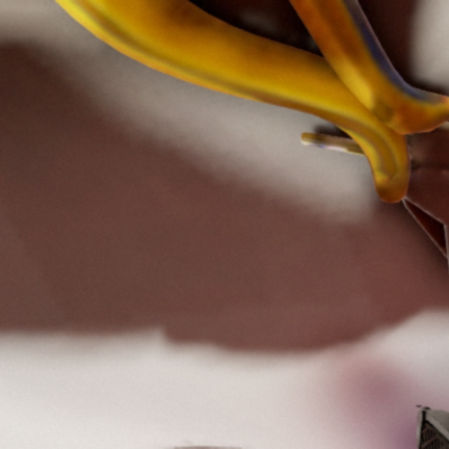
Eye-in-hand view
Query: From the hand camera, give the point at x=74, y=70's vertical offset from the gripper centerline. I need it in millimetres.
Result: up 31
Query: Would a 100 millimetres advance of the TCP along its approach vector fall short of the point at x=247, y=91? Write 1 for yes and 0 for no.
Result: 0
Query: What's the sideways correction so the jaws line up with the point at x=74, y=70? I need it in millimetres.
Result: left 19
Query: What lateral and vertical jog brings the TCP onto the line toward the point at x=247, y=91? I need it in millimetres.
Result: right 13 / up 30
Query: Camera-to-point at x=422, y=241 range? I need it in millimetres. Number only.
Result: 180
